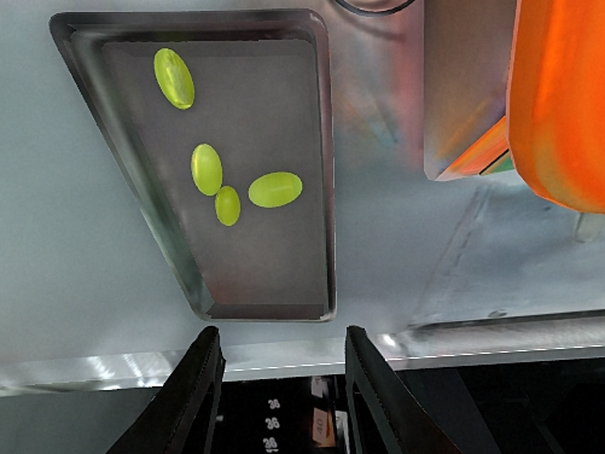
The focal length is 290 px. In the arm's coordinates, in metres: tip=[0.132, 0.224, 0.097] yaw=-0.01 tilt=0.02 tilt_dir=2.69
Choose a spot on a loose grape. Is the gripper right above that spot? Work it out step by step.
Loose grape: pixel (178, 79)
Going straight down, the gripper lands at: (283, 204)
Error right in the image: about -0.053 m
Error up in the image: about 0.068 m
Image right, in the arm's axes = (cos(yaw), sin(yaw)) = (cos(-0.01), sin(-0.01)) = (1.000, -0.010)
Image up, in the arm's axes = (-sin(yaw), cos(yaw)) = (0.010, 1.000)
Move = error right * image right + error up * image up = -0.053 * (1.000, -0.010) + 0.068 * (0.010, 1.000) = (-0.052, 0.069) m
Target = tip + move = (0.132, 0.224) + (-0.052, 0.069) = (0.080, 0.293) m
Distance to move = sqrt((-0.052)^2 + 0.069^2) = 0.086 m
Lined up (within 0.02 m)? 0.086 >= 0.02, so no
